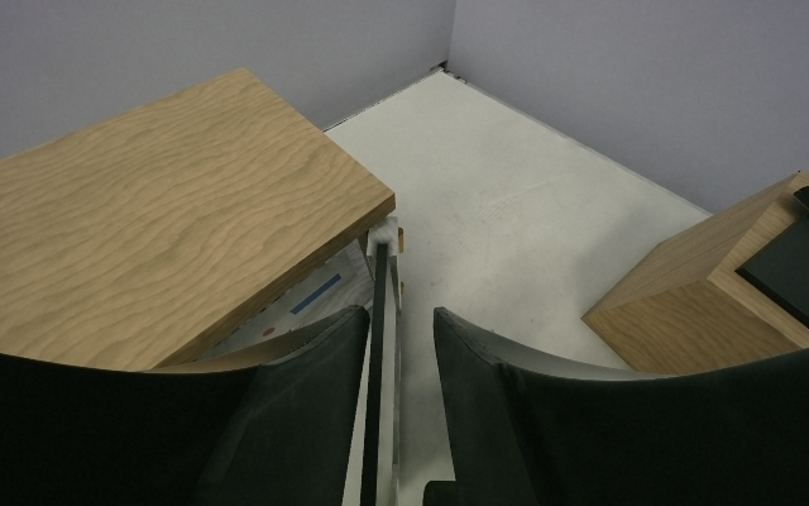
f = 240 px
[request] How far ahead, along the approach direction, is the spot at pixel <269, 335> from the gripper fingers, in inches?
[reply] Around 1.6 in.
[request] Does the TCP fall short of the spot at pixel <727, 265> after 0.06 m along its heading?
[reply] No.
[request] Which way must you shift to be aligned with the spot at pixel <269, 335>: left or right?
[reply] Left.
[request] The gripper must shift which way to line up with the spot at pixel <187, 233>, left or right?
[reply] Left.
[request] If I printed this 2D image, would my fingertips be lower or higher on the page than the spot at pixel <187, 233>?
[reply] Lower.
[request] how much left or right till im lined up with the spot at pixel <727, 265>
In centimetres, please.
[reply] Right by 19.7 cm.
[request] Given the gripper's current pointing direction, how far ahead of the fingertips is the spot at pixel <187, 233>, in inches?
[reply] Around 0.4 in.
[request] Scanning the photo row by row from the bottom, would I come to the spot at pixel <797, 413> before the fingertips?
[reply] Yes.
